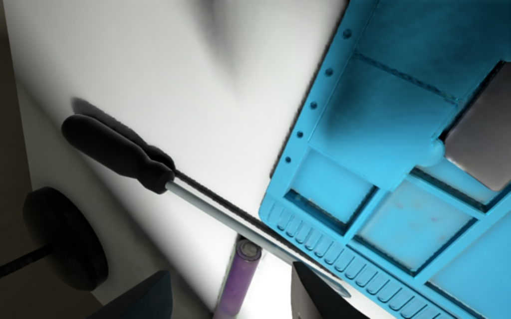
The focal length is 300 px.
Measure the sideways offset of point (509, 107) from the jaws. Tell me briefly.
8.8 centimetres to the right, more or less.
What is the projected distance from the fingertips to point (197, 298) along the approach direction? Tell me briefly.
13.3 centimetres along the approach axis.
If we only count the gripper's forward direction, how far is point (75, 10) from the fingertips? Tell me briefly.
Around 14.5 centimetres forward.
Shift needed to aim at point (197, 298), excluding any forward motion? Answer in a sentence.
Move 4.3 centimetres to the left and 12.9 centimetres down.
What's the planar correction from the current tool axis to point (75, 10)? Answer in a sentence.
The move is 11.4 centimetres to the left and 9.9 centimetres up.
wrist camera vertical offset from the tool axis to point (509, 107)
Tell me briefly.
Just 5.1 centimetres up.
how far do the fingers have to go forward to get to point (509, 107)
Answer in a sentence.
That'd be 2.0 centimetres.
